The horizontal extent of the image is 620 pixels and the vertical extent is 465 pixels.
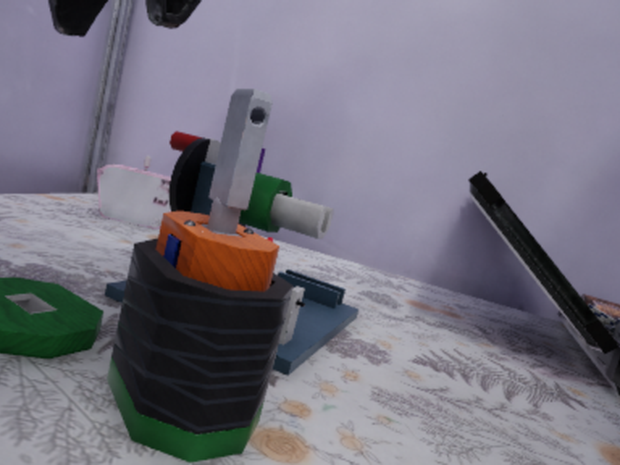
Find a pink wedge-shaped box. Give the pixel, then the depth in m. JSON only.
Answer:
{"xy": [146, 197], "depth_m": 0.649}

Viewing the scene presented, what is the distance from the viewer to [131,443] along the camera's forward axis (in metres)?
0.20

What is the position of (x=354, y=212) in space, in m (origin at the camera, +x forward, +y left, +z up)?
(0.831, -0.080, 0.036)

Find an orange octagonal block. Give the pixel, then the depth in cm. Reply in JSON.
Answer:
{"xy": [228, 257], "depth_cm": 20.2}

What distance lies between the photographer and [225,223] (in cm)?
22.8

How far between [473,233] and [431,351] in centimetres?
40.8

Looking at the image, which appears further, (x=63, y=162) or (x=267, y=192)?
(x=63, y=162)

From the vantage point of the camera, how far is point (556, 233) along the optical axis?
0.78m

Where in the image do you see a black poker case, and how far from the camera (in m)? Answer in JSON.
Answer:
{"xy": [615, 364], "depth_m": 0.456}

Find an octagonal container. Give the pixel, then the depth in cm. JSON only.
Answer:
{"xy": [178, 360], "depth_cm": 19.8}

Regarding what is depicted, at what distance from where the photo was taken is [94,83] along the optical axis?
2.792 feet

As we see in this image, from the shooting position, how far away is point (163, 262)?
21.7cm

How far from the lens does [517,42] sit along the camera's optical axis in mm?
761

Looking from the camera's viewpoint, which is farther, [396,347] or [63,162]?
[63,162]

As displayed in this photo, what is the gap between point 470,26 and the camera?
2.526 ft

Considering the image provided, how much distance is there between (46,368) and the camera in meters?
0.24

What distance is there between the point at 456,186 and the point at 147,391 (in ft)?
2.28

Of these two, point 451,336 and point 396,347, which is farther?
point 451,336

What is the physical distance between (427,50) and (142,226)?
0.55 m

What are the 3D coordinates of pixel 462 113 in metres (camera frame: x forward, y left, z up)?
(0.785, -0.258, 0.201)

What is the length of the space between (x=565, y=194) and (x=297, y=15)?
1.812 ft
